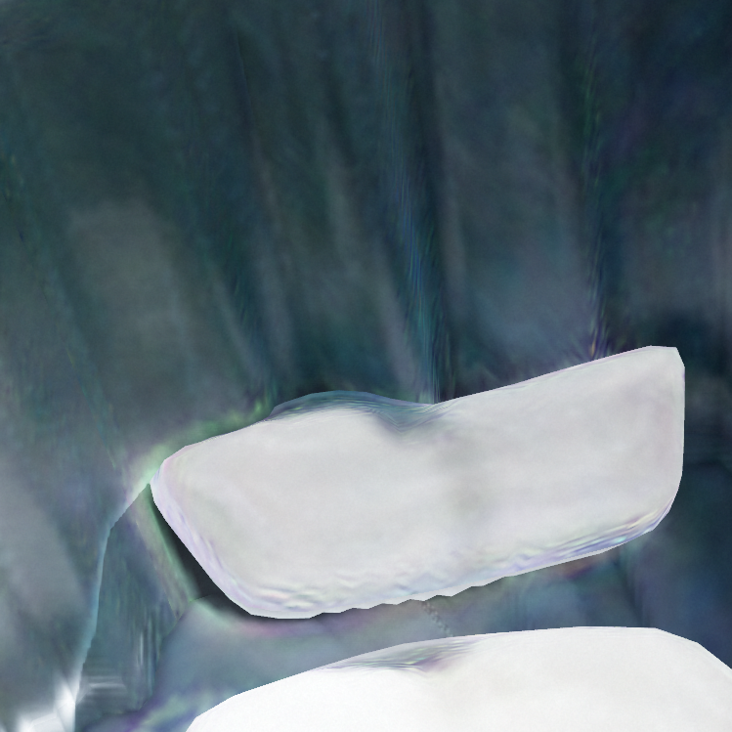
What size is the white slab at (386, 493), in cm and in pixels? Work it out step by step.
Physical span ≈ 7.3 cm
Opposite edges: (170, 525), (683, 451)
Span in pixels = √((683 - 170)² + (525 - 451)²) = 518 px
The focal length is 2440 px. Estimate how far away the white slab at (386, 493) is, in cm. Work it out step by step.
Depth = focal length × physical span / span in pixels = 2440 × 7.3 / 518 = 34.4 cm
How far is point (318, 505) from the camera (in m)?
0.332
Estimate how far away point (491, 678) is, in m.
0.306
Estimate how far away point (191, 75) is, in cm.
34.8
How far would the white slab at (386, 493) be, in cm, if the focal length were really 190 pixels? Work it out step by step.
Depth = focal length × physical span / span in pixels = 190 × 7.3 / 518 = 2.7 cm
